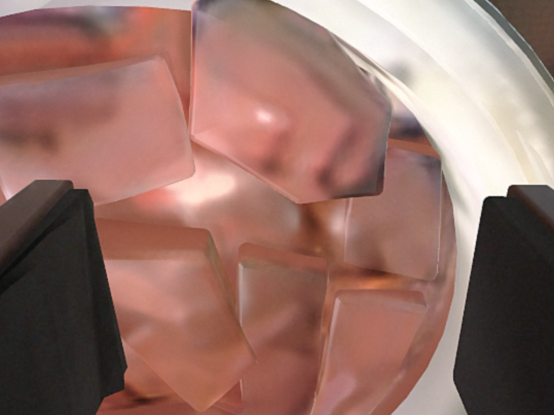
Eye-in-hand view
Kindly provide the distance between the surface at [434, 310] and the reddish-pink chunk near [283, 120]. In cm, please. Round it. Tell me briefly.
~6 cm
From where this photo was taken, how far away is the surface at [205, 143] in cm? Round it. Tell me briefly.
It's about 10 cm away.
How far away from the viewer does the reddish-pink chunk near [283, 120] sit in cm? Round it. Tell me briefly.
Maybe 10 cm.
distance camera the surface at [484, 99]
In cm, please. Round it. Tell me briefly.
Around 9 cm.
